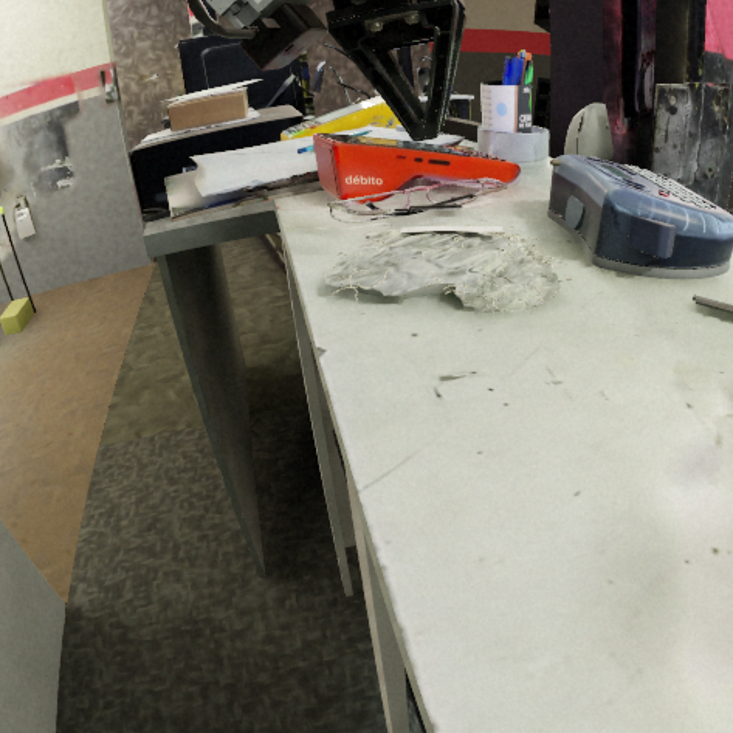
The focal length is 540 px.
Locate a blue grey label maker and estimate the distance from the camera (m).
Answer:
(645,236), 0.304 m

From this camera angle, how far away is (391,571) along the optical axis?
159 mm

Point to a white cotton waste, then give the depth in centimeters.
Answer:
(530, 281), 29.7 centimeters

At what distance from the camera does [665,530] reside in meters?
0.158

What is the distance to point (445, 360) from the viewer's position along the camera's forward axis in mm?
256

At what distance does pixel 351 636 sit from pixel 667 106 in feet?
4.507

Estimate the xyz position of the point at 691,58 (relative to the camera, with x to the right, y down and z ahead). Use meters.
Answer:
(0.368, -0.365, 0.474)

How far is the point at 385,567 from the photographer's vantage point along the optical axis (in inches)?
6.29

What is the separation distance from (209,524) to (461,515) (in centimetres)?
169.4

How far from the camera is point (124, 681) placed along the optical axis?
3.977 ft

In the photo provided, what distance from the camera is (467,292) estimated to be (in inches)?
11.42

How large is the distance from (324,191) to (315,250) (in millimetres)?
179

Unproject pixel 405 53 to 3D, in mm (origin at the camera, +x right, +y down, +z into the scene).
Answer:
(69, -612, 930)

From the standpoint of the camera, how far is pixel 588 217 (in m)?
0.354

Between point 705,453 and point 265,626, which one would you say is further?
point 265,626

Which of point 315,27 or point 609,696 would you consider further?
point 315,27

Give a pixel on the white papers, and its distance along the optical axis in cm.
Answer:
(240,169), 57.7 cm

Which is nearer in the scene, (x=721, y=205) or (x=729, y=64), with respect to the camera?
(x=729, y=64)

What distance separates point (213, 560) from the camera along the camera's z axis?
1.575 m

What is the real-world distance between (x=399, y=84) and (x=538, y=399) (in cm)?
21.0
